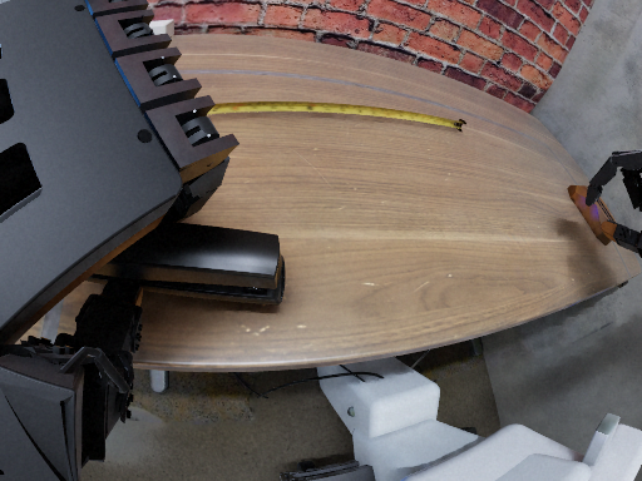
Q1. The tape measure located at <448, 122> — depth? Give it in mm. Digits only.
A1. 455

Q2. When you look at this photo, can you tell me which of the two, the point at <424, 426> or the point at <420, 152>, is positioned farther away from the camera that took it?
A2. point at <424, 426>

Q3. I need to know which of the point at <136, 59> and the point at <280, 413> is farther from the camera.
A3. point at <280, 413>

Q4. Is the point at <438, 460> out past 300 millimeters from the camera? Return a boolean.
A4. true

Q5. Distance of the point at <472, 396> from the lens? Give it in mm. Digits only.
A5. 1031

Q6. How far off is the point at <418, 411> from whoever took this picture? Give it in mm. Digits only.
A6. 569

Q7. The point at <136, 59> is how far from the tape measure located at <448, 122>? Give it in mm. Digits only.
A7. 509

